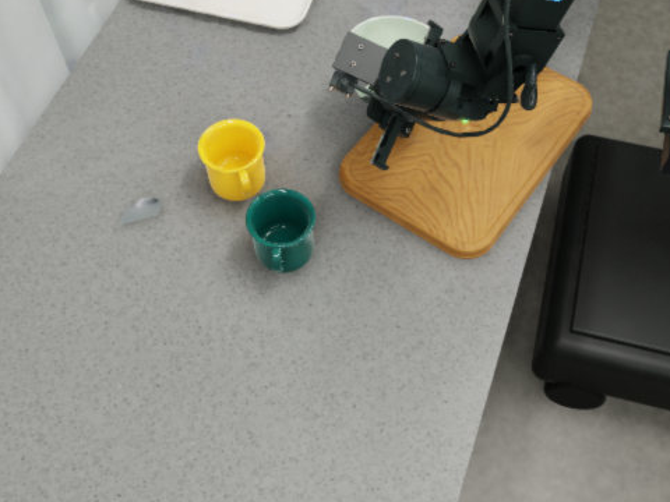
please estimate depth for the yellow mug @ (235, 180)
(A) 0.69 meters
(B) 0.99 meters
B
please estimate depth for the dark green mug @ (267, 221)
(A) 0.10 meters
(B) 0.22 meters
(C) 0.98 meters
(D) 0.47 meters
C
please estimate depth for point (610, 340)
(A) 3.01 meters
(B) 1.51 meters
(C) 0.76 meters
B
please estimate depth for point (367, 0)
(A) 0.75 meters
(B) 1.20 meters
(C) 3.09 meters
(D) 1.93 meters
B
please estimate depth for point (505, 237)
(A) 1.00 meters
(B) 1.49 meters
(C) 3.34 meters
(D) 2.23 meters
A
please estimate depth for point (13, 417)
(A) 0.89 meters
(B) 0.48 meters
A
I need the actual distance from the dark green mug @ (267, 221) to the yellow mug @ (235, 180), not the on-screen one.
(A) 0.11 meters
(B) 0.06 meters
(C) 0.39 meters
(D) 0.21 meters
B
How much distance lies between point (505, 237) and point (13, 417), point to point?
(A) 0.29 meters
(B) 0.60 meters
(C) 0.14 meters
B
